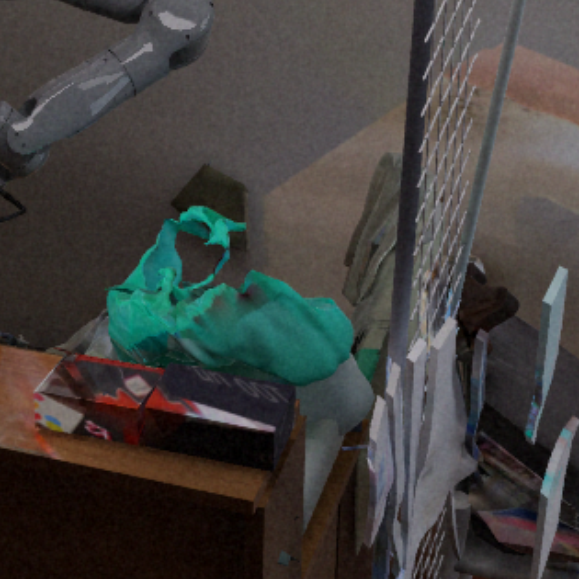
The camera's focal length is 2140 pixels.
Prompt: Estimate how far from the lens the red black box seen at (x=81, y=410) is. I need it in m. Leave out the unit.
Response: 2.49

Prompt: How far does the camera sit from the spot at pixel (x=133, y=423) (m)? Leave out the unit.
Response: 2.48

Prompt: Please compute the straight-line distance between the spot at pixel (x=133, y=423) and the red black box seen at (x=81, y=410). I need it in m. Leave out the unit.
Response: 0.06

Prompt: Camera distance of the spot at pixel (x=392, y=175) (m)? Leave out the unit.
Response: 3.66

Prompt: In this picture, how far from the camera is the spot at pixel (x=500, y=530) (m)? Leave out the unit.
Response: 3.14

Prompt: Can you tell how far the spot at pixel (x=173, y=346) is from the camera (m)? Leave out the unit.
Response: 2.75

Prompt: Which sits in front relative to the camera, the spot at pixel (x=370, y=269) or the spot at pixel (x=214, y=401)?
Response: spot at pixel (x=214, y=401)

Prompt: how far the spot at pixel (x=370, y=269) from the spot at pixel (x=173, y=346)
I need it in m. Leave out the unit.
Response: 0.89

